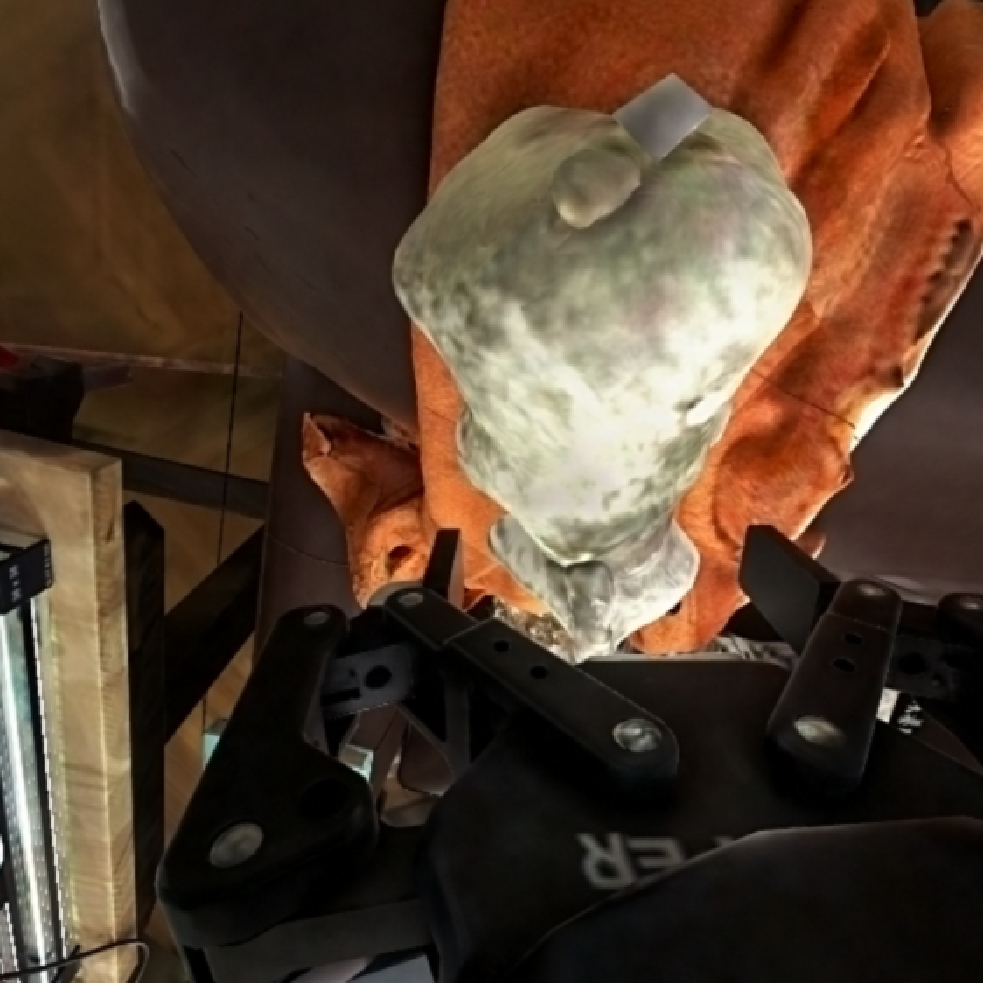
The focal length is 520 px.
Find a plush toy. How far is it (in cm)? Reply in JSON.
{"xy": [618, 271], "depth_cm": 10.4}
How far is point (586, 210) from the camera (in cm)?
10.1
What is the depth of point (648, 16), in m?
0.15
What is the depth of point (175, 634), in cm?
56.9
